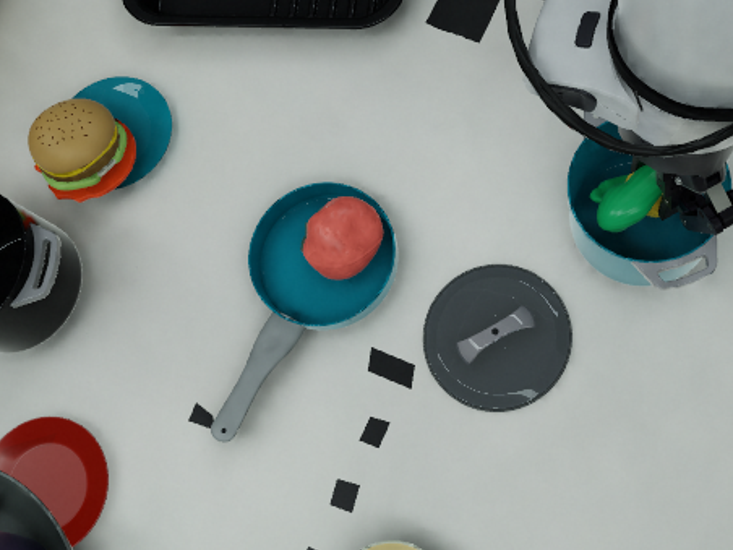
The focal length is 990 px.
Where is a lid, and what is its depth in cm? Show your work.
Position in the image: (526, 343)
Endpoints: (423, 338), (572, 338)
Apparent span = 572 − 423 = 149 px
Physical span ≈ 11.1 cm
Distance from the camera = focal length × physical span / apparent span = 990 × 11.1 / 149 = 73.8 cm
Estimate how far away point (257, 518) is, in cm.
72.4
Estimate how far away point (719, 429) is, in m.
0.710
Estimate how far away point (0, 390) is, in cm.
77.4
